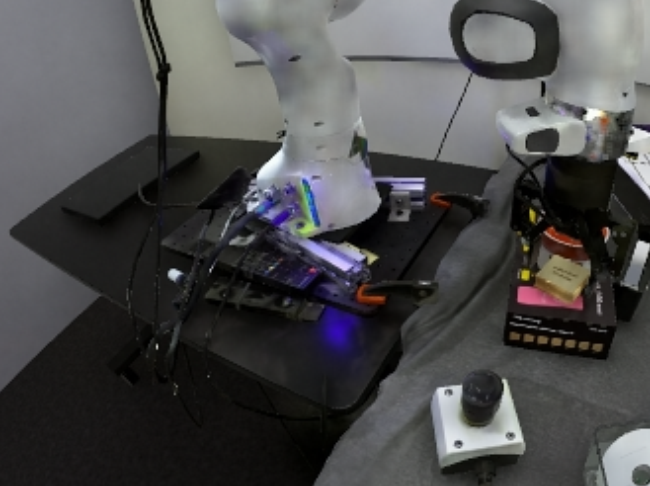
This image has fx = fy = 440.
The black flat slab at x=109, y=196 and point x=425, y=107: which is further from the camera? point x=425, y=107
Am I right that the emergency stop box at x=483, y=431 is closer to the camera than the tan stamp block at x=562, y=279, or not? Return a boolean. true
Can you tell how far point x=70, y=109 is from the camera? approximately 1.652 m
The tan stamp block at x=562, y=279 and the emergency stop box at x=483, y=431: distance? approximately 0.206 m
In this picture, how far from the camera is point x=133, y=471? approximately 1.177 m
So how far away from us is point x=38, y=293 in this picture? approximately 1.685 m
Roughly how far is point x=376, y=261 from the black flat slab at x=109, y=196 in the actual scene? approximately 0.738 m
